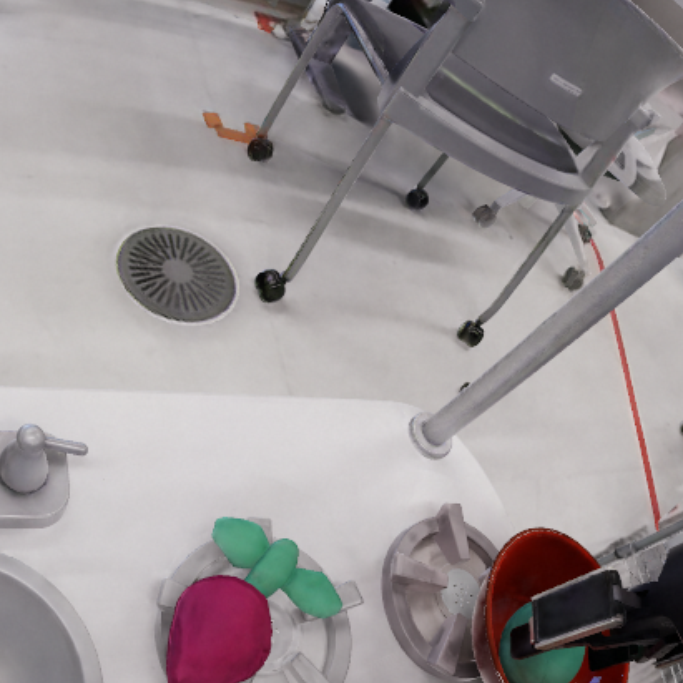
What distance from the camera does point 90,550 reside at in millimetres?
342

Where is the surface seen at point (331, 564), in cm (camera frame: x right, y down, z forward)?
(-0.6, 15.4, 42.4)

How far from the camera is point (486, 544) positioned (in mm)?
495

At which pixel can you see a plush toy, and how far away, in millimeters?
[221, 643], 289 millimeters

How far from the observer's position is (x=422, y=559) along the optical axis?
0.459 m

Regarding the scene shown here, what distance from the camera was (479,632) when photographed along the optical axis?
37.8 centimetres

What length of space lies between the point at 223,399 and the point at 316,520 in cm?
11.1

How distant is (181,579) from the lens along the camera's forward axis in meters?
0.350

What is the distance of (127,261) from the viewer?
1062 millimetres

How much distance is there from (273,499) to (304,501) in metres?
0.025

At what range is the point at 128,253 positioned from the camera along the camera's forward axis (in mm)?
1075

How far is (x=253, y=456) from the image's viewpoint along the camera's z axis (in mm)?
443

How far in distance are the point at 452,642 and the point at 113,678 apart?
23.3 centimetres

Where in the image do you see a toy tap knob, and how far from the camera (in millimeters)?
(24, 471), 308 millimeters

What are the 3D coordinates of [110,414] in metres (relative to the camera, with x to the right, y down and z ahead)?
(-0.154, 0.047, 0.403)

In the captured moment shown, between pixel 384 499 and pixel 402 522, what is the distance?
0.076 ft
